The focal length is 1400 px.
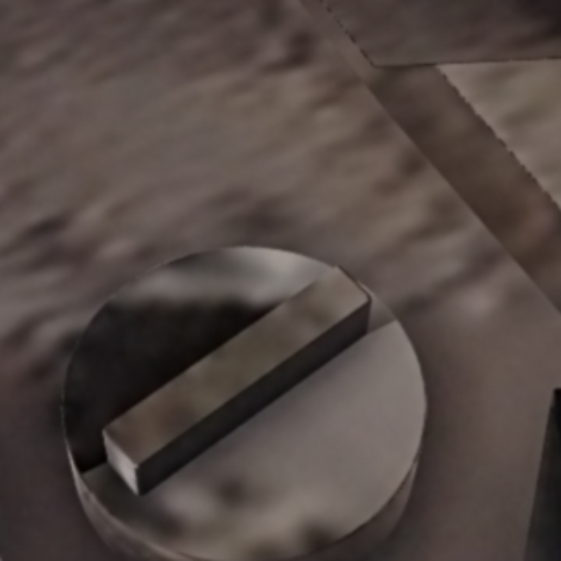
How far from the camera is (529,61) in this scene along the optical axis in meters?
0.209

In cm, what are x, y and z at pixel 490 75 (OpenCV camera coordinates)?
(3.0, -3.0, 20.7)

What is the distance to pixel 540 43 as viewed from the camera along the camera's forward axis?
0.210m

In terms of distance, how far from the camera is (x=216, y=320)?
16.6 cm

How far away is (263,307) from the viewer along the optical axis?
6.60 inches

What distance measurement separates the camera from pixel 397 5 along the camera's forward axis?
0.214 meters

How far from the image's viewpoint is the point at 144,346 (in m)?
0.164

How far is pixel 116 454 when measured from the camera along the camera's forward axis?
0.150 m

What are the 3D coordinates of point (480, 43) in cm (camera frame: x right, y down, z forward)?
(2.9, -3.5, 21.0)

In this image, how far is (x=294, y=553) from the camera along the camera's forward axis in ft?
0.492

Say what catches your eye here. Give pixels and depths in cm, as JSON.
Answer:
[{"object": "knob", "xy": [245, 377], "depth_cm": 15.3}]
